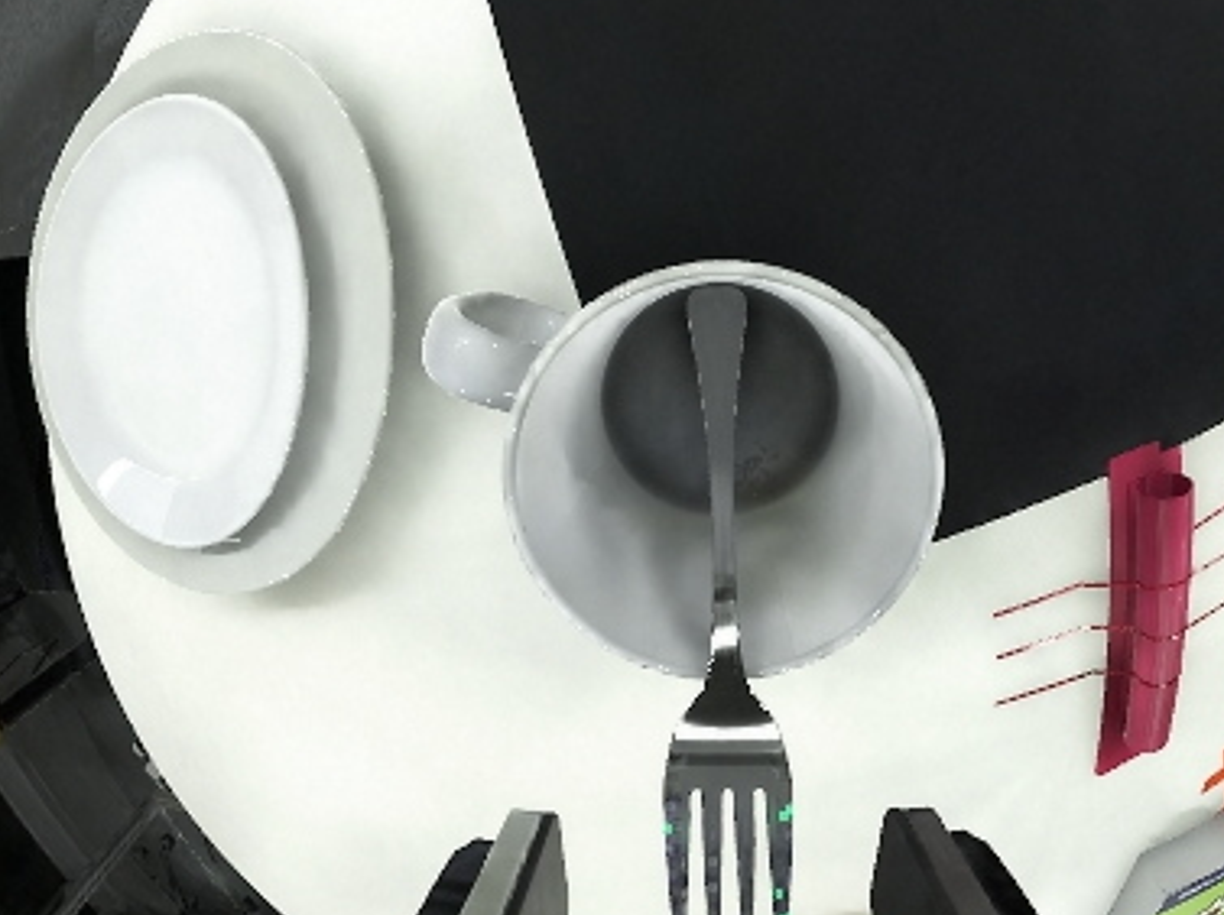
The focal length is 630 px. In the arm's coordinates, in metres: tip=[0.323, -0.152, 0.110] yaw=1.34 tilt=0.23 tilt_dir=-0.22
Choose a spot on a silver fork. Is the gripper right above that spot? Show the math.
Silver fork: at (735, 744)
Spot straight below the gripper: (715, 678)
Gap right in the picture ≈ 0.004 m
Gap up in the picture ≈ -0.011 m
Picture right, in the arm's axes = (cos(yaw), sin(yaw)) = (cos(1.34), sin(1.34)) = (0.229, 0.973)
Picture up, in the arm's axes = (-sin(yaw), cos(yaw)) = (-0.973, 0.229)
Move = gap right × picture right + gap up × picture up = 0.004 × (0.229, 0.973) + (-0.011) × (-0.973, 0.229) = (0.012, 0.001) m
Target = tip + move = (0.323, -0.152) + (0.012, 0.001) = (0.335, -0.151) m
Length of the move = √(0.012² + 0.001²) = 0.012 m
Lined up (within 0.02 m)? 0.012 < 0.02, so yes
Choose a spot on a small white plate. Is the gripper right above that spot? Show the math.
Small white plate: at (131, 348)
Spot straight below the gripper: (715, 678)
Gap right in the picture ≈ -0.258 m
Gap up in the picture ≈ 0.066 m
Picture right, in the arm's axes = (cos(yaw), sin(yaw)) = (cos(1.34), sin(1.34)) = (0.229, 0.973)
Picture up, in the arm's axes = (-sin(yaw), cos(yaw)) = (-0.973, 0.229)
Move = gap right × picture right + gap up × picture up = -0.258 × (0.229, 0.973) + 0.066 × (-0.973, 0.229) = (-0.123, -0.236) m
Target = tip + move = (0.323, -0.152) + (-0.123, -0.236) = (0.200, -0.388) m
Length of the move = √((-0.123)² + (-0.236)²) = 0.266 m
Lined up (within 0.02 m)? 0.266 ≥ 0.02, so no
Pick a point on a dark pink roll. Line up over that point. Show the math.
Dark pink roll: at (1134, 481)
Spot straight below the gripper: (715, 678)
Gap right in the picture ≈ 0.183 m
Gap up in the picture ≈ 0.004 m
Picture right, in the arm's axes = (cos(yaw), sin(yaw)) = (cos(1.34), sin(1.34)) = (0.229, 0.973)
Picture up, in the arm's axes = (-sin(yaw), cos(yaw)) = (-0.973, 0.229)
Move = gap right × picture right + gap up × picture up = 0.183 × (0.229, 0.973) + 0.004 × (-0.973, 0.229) = (0.038, 0.179) m
Target = tip + move = (0.323, -0.152) + (0.038, 0.179) = (0.361, 0.027) m
Length of the move = √(0.038² + 0.179²) = 0.183 m
Already lined up (within 0.02 m)? 0.183 ≥ 0.02, so no
